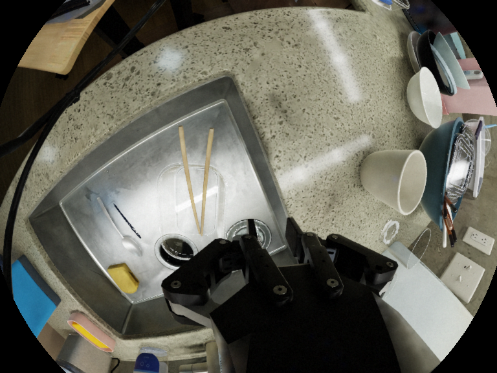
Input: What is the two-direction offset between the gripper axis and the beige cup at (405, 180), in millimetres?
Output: 239 mm right, 37 mm up
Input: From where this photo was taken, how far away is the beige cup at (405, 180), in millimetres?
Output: approx. 215 mm
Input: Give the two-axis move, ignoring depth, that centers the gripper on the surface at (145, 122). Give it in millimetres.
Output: 172 mm left, 119 mm up
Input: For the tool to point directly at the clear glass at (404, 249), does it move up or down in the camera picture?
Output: down
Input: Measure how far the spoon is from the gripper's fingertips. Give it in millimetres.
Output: approx. 395 mm
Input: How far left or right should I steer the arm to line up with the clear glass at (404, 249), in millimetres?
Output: 264 mm right
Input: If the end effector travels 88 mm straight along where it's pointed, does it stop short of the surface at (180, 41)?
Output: no
